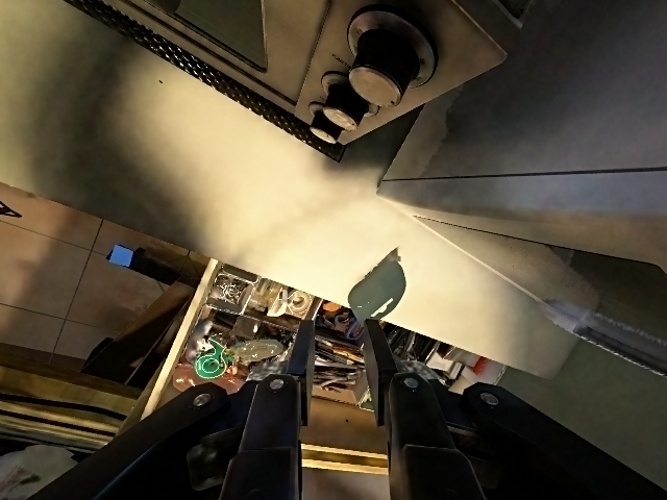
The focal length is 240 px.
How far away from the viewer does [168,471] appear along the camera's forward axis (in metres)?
0.062

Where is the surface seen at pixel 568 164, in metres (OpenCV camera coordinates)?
(0.124, -0.045, 0.126)

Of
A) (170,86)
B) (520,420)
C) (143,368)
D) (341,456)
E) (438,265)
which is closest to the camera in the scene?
(520,420)

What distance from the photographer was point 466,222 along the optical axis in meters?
0.195

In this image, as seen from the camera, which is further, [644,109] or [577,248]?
[577,248]

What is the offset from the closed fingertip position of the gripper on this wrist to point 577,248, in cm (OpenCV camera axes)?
(13.6, -4.3, 2.3)

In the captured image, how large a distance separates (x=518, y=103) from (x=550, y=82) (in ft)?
0.062

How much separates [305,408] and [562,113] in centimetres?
20.6

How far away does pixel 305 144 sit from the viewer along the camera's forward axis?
12.38 inches

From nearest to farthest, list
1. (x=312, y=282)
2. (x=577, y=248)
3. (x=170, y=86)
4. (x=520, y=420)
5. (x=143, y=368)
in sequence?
1. (x=520, y=420)
2. (x=577, y=248)
3. (x=170, y=86)
4. (x=312, y=282)
5. (x=143, y=368)

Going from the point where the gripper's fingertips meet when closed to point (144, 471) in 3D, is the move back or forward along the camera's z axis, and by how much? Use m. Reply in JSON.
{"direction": "back", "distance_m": 0.066}

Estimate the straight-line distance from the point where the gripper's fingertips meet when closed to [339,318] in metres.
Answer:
0.524

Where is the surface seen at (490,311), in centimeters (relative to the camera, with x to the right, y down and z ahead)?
(30.8, 12.2, 47.2)

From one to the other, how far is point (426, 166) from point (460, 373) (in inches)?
27.60

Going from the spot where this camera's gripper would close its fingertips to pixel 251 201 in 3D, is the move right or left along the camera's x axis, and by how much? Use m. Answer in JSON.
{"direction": "left", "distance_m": 0.111}

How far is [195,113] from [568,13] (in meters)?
0.345

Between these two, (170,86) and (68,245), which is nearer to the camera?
(170,86)

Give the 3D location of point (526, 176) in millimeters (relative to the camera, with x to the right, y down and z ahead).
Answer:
(116, -44, 144)

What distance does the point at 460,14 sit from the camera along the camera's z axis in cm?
8.4

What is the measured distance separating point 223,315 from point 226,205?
28.2 centimetres

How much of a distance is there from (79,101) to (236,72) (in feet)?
0.561

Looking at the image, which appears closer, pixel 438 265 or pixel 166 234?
pixel 166 234

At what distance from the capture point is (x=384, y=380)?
0.076 metres

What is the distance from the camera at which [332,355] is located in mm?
623

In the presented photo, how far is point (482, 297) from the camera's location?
0.457m

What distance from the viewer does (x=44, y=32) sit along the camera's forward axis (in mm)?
232

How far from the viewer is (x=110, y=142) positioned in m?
0.265
